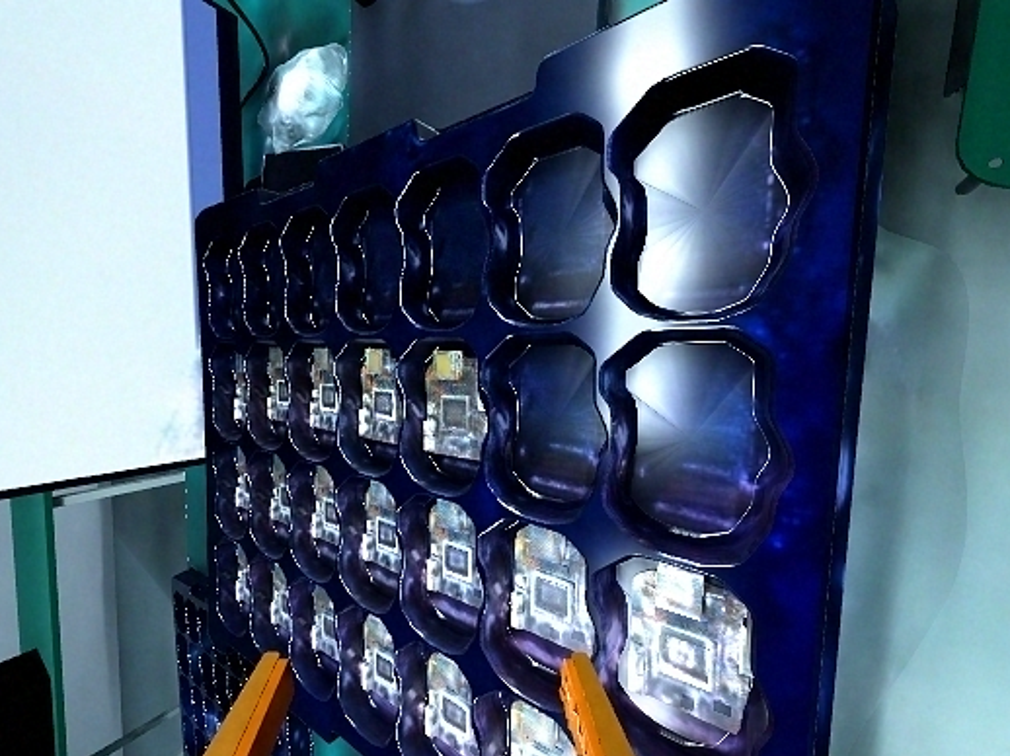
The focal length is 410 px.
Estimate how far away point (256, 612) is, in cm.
32.0
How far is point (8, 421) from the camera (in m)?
0.357
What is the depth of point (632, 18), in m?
0.135
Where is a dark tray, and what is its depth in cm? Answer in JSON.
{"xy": [414, 244], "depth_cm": 20.9}
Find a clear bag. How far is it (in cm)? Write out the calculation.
Position in the image: (314, 88)
Edge pixels: (286, 149), (322, 47)
Span in the image = √((322 - 286)² + (149 - 47)²) = 108 px
Physical span ≈ 11.4 cm
Depth = focal length · physical span / span in the image = 410 · 11.4 / 108 = 43.3 cm
